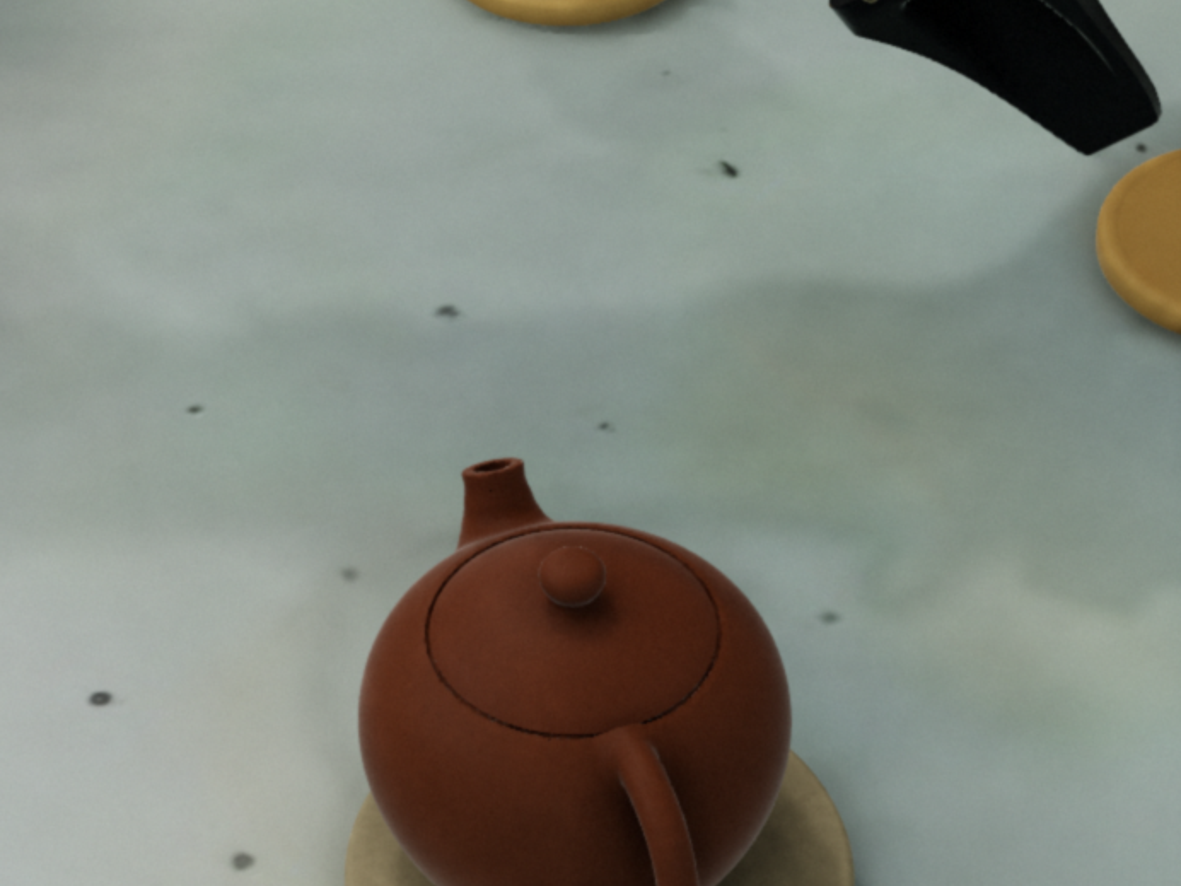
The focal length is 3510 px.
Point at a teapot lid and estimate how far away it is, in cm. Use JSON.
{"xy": [587, 613], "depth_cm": 69.0}
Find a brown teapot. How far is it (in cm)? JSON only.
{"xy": [490, 818], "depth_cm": 68.2}
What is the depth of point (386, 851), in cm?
73.8
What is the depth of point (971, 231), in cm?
88.7
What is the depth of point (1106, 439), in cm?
82.8
